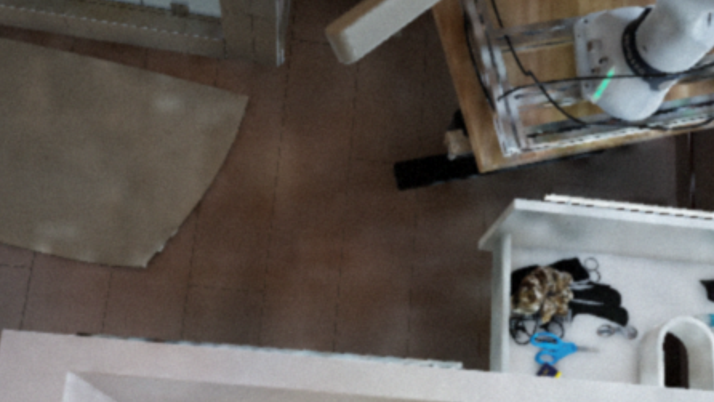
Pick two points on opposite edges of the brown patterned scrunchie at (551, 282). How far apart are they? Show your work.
Real size ~ 10.1 cm
Edge pixels: (518, 286), (568, 301)
Size in the image = sqrt((568 - 518)**2 + (301 - 286)**2) = 52 px
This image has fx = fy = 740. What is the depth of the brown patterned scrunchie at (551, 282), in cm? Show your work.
Distance from the camera = focal length * real size / size in the image = 740 * 10.1 / 52 = 143.7 cm
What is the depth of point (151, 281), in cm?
193.7
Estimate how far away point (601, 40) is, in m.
1.321
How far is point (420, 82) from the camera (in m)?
2.172
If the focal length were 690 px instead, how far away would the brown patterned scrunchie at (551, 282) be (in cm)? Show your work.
Distance from the camera = focal length * real size / size in the image = 690 * 10.1 / 52 = 134.0 cm
